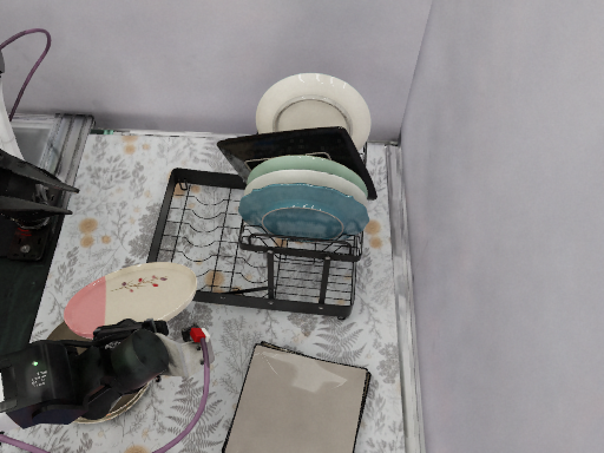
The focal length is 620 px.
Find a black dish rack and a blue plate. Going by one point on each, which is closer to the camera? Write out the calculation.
Black dish rack: pixel (214, 297), depth ≈ 118.2 cm
Blue plate: pixel (291, 217), depth ≈ 96.9 cm
Compare the depths: 96.9 < 118.2
Answer: blue plate
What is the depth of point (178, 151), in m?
1.44
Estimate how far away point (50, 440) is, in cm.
107.6
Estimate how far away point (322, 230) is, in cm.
100.3
